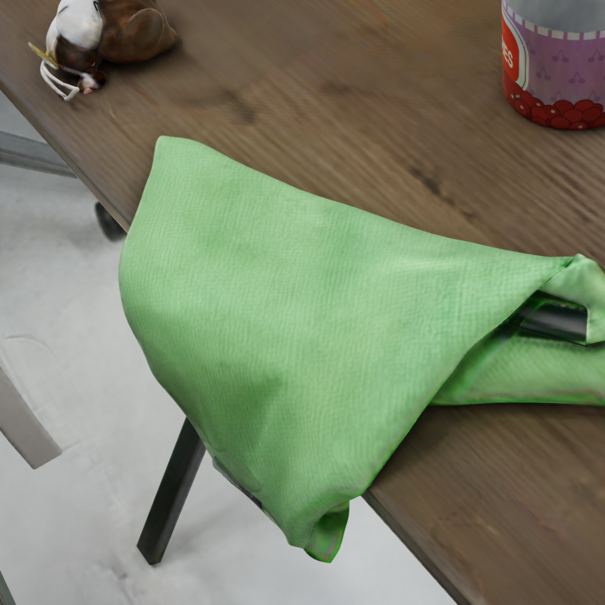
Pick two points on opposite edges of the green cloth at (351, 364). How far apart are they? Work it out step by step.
True span ≈ 12.8 cm
Edge pixels: (298, 547), (394, 221)
Apparent span = sqrt((394 - 298)^2 + (547 - 221)^2) = 340 px
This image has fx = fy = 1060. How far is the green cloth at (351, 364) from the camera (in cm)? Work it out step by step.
Distance = focal length * true span / apparent span = 1060 * 12.8 / 340 = 39.9 cm
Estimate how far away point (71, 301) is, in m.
1.374
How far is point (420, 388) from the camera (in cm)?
36.1
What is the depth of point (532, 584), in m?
0.339
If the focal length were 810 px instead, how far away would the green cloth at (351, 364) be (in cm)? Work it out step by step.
Distance = focal length * true span / apparent span = 810 * 12.8 / 340 = 30.5 cm
